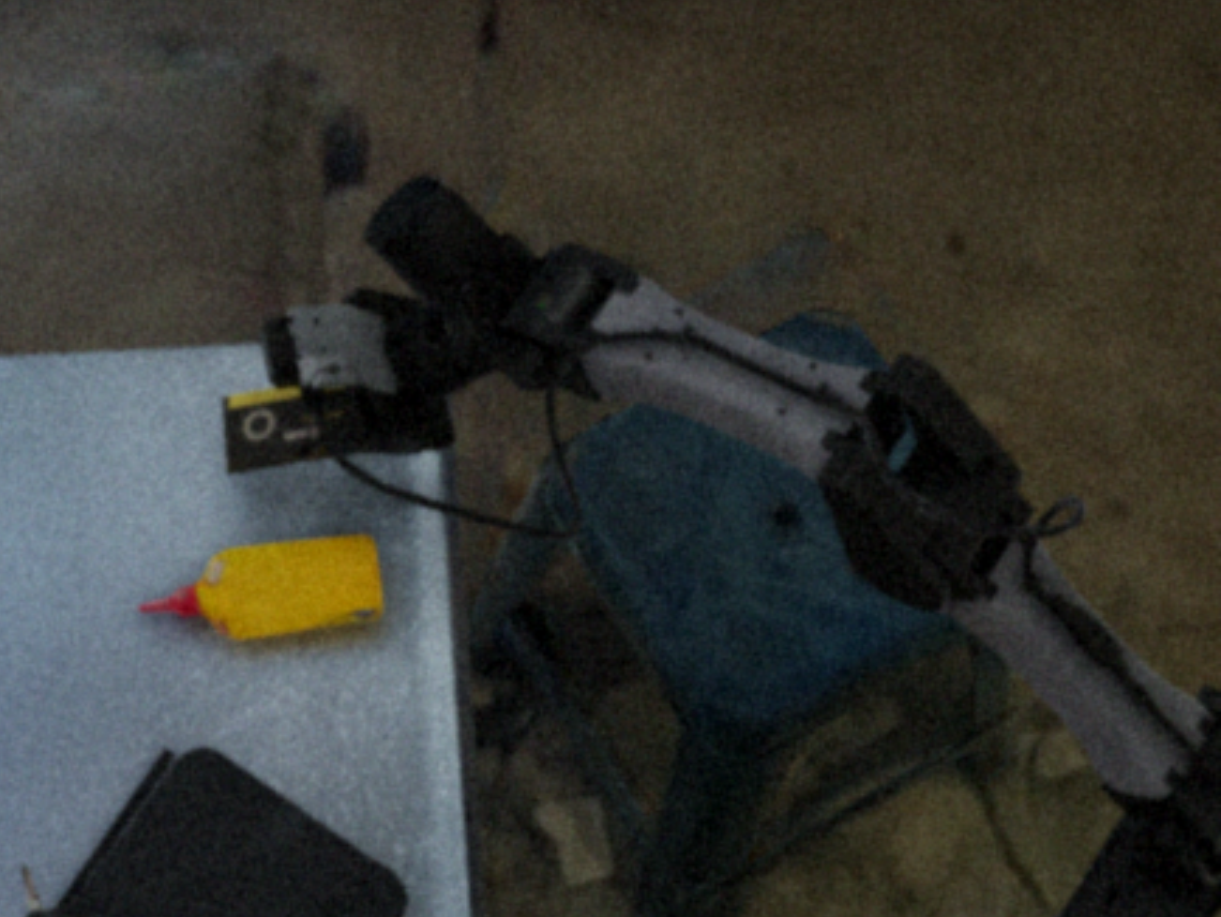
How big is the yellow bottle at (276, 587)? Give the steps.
Real size ≈ 12.1 cm
Edges: (197, 599), (379, 573)
Apparent size = √((379 − 197)² + (599 − 573)²) = 184 px
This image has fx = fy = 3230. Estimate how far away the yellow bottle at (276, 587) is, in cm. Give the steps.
Distance = focal length × real size / apparent size = 3230 × 12.1 / 184 = 212.4 cm
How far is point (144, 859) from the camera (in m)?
2.012
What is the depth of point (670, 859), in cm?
262.3
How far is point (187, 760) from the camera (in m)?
2.033
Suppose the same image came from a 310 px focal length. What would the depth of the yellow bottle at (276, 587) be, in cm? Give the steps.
Distance = focal length × real size / apparent size = 310 × 12.1 / 184 = 20.4 cm
